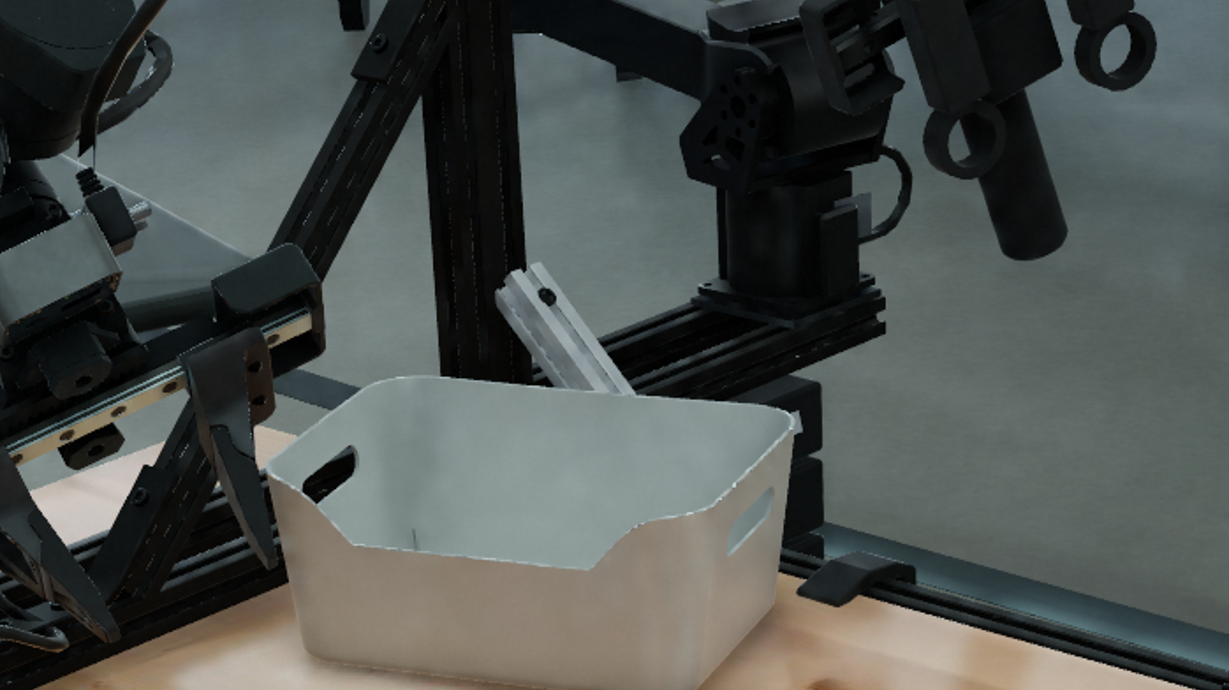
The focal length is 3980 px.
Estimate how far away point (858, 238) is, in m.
1.95
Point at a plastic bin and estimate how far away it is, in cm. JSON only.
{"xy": [682, 565], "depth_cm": 154.6}
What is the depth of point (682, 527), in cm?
153.7
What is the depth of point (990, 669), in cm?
158.7
